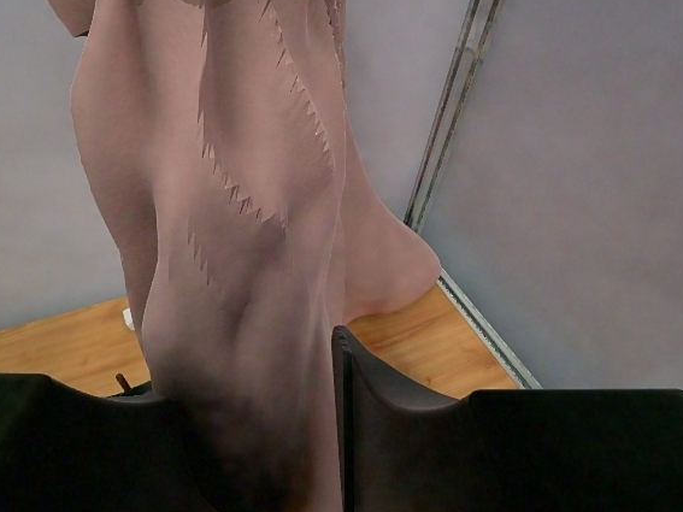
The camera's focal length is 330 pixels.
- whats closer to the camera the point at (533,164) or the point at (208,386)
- The point at (208,386), I think.
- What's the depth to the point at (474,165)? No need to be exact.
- Maybe 0.54 m.
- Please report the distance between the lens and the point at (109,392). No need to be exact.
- Around 0.40 m.
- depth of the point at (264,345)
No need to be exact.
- That's 0.06 m.
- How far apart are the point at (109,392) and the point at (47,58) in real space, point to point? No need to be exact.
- 0.39 m
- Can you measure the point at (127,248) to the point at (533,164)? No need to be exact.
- Around 0.49 m.
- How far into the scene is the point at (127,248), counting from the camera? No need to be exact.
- It's 0.06 m away.
